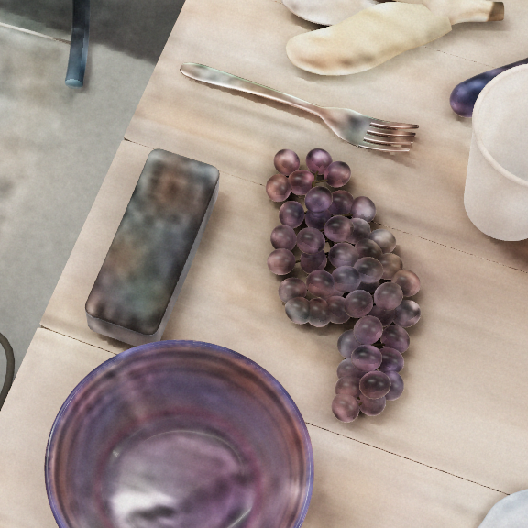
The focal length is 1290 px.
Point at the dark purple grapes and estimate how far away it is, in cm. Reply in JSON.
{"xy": [350, 271], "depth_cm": 84.6}
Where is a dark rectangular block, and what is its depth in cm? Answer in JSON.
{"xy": [134, 269], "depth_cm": 85.2}
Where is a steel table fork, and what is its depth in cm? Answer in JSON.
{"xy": [352, 130], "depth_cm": 92.0}
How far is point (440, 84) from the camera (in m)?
0.94
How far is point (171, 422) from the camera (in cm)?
83.7
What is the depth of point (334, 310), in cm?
85.1
